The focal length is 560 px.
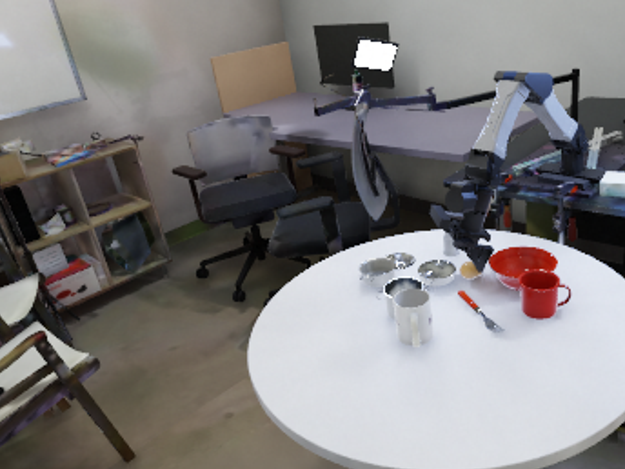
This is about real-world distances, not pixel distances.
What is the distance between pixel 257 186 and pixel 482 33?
1.413 meters

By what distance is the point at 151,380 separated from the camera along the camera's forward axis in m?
2.506

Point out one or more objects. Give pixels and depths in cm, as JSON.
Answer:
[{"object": "armchair", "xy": [28, 371], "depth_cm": 205.9}, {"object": "white box", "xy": [615, 182], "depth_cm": 141.5}, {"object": "office chair", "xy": [347, 228], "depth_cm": 252.5}]

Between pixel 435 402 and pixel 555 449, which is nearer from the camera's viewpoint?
pixel 555 449

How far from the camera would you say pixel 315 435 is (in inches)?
40.33

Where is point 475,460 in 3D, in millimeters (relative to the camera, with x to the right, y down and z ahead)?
(270, 372, 899)

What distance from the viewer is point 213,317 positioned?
2.891 metres

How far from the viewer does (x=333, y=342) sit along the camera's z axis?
1.268 meters

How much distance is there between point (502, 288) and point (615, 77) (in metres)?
1.569

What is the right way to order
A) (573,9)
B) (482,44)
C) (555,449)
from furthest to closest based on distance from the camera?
(482,44) > (573,9) > (555,449)

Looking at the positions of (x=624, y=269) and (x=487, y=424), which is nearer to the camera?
(x=487, y=424)

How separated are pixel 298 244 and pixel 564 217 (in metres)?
1.244

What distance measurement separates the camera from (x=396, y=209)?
252.9 centimetres

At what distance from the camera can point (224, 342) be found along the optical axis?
8.753 feet

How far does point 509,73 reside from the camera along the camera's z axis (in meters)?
1.301

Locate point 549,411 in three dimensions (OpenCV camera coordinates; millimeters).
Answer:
(425, 316, 958)

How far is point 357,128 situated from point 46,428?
171.3 cm

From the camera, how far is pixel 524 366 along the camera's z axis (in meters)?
1.075
